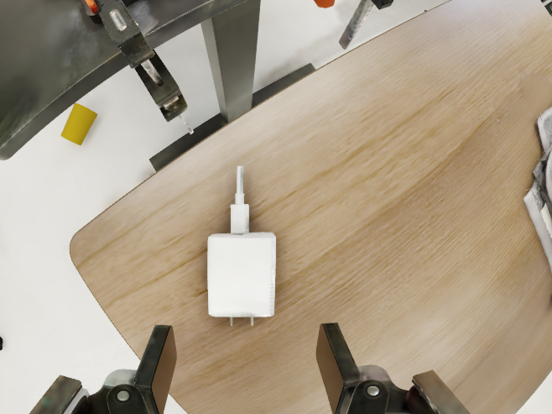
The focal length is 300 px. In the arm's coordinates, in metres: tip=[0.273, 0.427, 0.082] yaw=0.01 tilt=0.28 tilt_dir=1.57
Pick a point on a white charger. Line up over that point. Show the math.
White charger: at (249, 283)
Where the gripper would land: (244, 308)
Offset right in the image ~ 0.002 m
Offset up in the image ~ 0.016 m
Image right, in the arm's axes = (cos(yaw), sin(yaw)) = (cos(0.01), sin(0.01)) = (1.000, 0.010)
Image up, in the arm's axes = (-sin(yaw), cos(yaw)) = (-0.010, 1.000)
Move = offset right * image right + offset up * image up = 0.002 * (1.000, 0.010) + 0.016 * (-0.010, 1.000) = (0.002, 0.016) m
Goal = tip + move = (0.273, 0.427) + (0.002, 0.016) = (0.275, 0.443) m
Length of the move = sqrt(0.002**2 + 0.016**2) = 0.016 m
Lined up already (within 0.02 m)? 0.016 < 0.02, so yes
